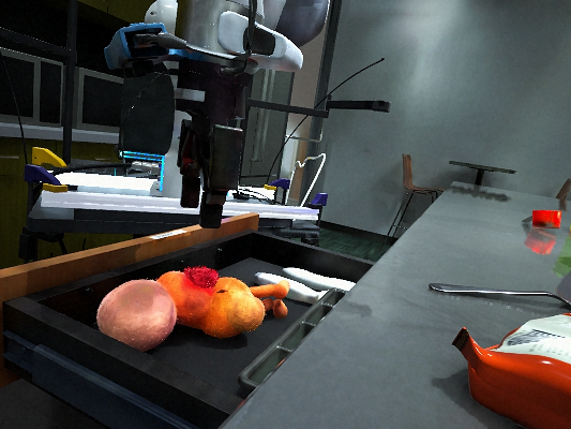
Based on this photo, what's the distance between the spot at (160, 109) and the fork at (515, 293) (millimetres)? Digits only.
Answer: 1227
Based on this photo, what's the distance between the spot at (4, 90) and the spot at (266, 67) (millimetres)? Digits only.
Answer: 1703
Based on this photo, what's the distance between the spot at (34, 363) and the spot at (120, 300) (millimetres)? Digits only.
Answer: 83
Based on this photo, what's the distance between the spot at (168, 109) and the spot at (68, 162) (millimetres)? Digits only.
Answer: 374
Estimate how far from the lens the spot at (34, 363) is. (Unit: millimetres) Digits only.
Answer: 337
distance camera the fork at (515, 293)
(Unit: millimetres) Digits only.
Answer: 366
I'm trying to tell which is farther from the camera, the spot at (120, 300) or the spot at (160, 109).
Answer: spot at (160, 109)
